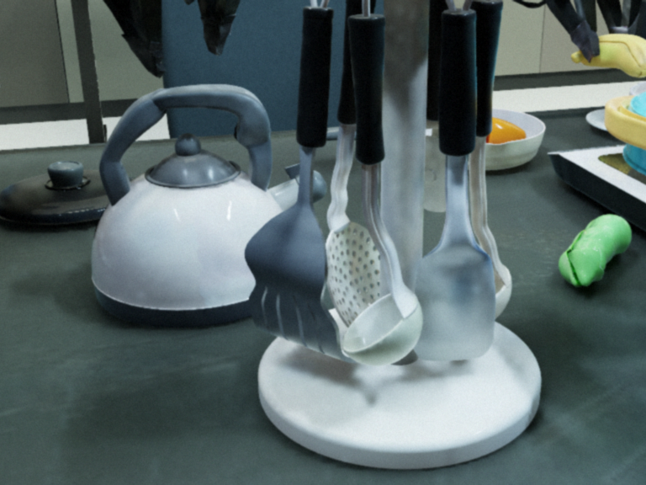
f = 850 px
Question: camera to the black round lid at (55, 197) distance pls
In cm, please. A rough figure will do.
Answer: 65 centimetres

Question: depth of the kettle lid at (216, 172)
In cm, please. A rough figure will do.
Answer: 50 centimetres

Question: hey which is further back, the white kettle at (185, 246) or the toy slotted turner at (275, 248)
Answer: The white kettle

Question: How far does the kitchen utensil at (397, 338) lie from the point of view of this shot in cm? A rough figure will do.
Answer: 36 centimetres

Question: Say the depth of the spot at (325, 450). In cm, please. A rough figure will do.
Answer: 37 centimetres

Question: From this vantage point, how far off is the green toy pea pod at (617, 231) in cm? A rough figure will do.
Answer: 53 centimetres

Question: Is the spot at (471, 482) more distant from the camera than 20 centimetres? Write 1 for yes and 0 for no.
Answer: 1

